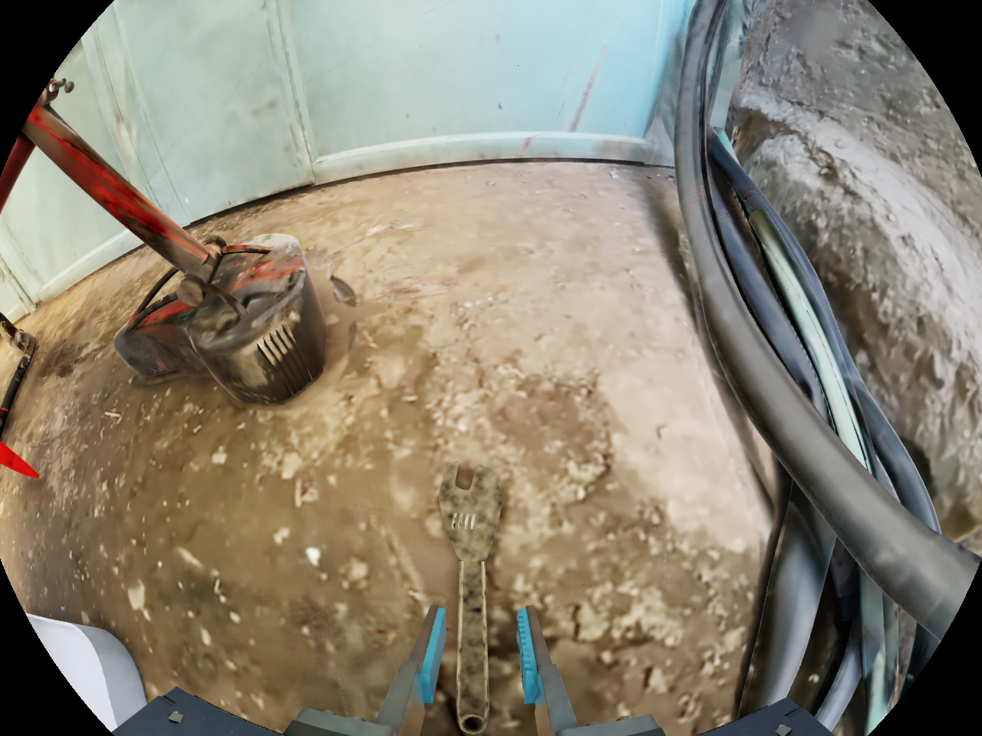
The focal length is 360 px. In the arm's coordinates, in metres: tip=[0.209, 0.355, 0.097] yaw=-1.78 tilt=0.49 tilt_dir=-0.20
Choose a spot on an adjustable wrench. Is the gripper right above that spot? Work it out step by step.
Adjustable wrench: pixel (467, 513)
Going straight down, the gripper lands at: (483, 616)
Error right in the picture ≈ -0.010 m
Error up in the picture ≈ 0.059 m
Picture right, in the arm's axes = (cos(yaw), sin(yaw)) = (cos(-1.78), sin(-1.78)) = (-0.208, -0.978)
Picture up, in the arm's axes = (-sin(yaw), cos(yaw)) = (0.978, -0.208)
Move = error right × picture right + error up × picture up = -0.010 × (-0.208, -0.978) + 0.059 × (0.978, -0.208) = (0.060, -0.002) m
Target = tip + move = (0.209, 0.355) + (0.060, -0.002) = (0.269, 0.353) m
Distance to move = √(0.060² + (-0.002)²) = 0.060 m
Lined up (within 0.02 m)? 0.060 ≥ 0.02, so no
